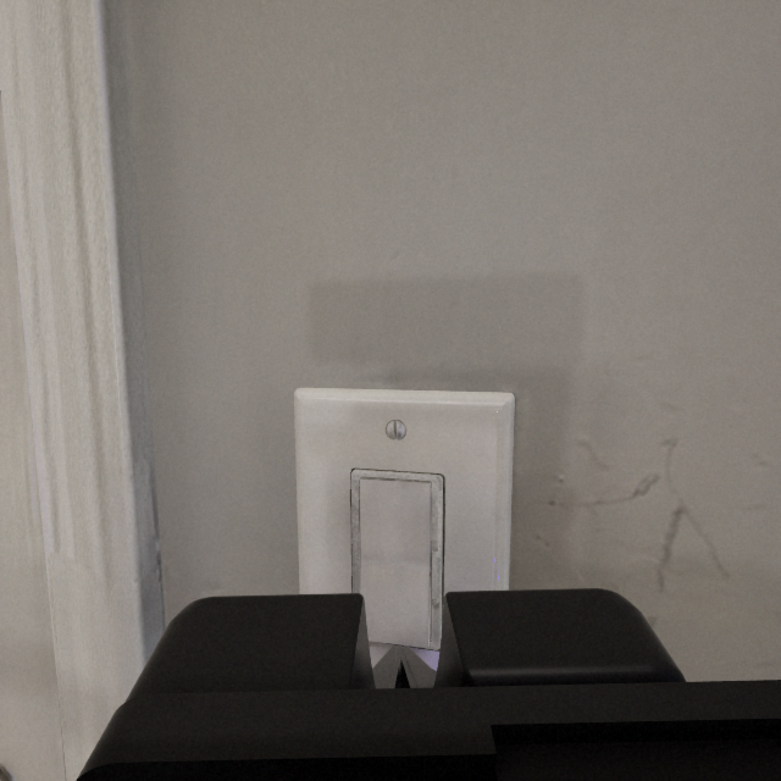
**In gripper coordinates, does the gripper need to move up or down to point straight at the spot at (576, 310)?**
up

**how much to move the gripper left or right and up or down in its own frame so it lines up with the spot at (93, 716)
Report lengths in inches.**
left 5.3 inches and down 2.9 inches

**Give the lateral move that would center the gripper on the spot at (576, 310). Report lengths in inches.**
right 2.3 inches

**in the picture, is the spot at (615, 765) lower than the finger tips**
yes

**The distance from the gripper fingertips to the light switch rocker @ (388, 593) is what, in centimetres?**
roughly 2.2 centimetres

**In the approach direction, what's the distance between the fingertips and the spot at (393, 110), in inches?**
roughly 2.8 inches

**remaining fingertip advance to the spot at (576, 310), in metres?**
roughly 0.041 metres

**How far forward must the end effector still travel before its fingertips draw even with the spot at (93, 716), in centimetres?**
roughly 3.2 centimetres

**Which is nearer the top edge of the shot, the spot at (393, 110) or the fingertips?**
the spot at (393, 110)

